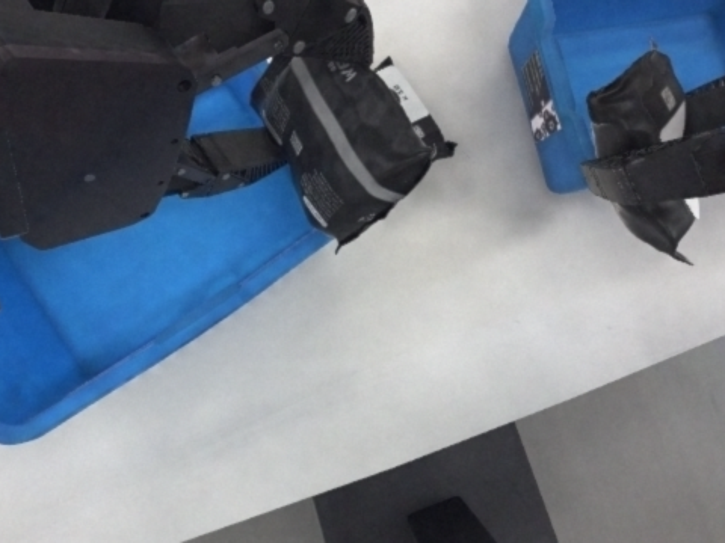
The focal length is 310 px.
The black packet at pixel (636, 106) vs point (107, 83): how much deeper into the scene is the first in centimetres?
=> 14.3 cm
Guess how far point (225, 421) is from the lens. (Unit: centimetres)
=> 27.6 cm
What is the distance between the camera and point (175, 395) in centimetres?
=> 26.9 cm
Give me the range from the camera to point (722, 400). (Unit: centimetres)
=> 129.4 cm
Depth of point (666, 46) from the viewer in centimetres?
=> 41.3 cm
